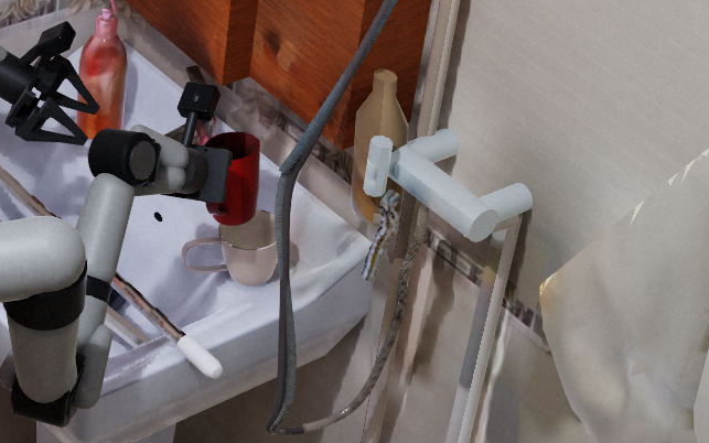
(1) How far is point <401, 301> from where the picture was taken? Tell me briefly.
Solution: The distance from the camera to point <401, 301> is 2.94 meters.
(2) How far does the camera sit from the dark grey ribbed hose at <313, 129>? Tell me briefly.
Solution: The depth of the dark grey ribbed hose at <313, 129> is 2.79 meters.
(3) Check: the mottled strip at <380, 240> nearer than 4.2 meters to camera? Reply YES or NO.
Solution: YES.
